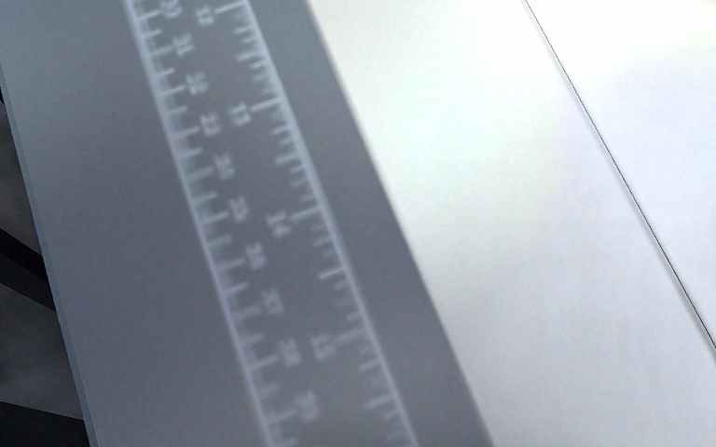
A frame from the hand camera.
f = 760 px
Find the depth of the spot at (83, 434). Answer in inches. Just the number.
24.2
Find the depth of the spot at (694, 14). Answer in inches. Just the number.
6.2
Find the depth of the spot at (9, 147). Answer in inches. Just the number.
37.3
Find the depth of the spot at (7, 173). Answer in inches. Just the number.
36.8
Find the depth of the spot at (714, 186). Answer in inches. Just the number.
5.7
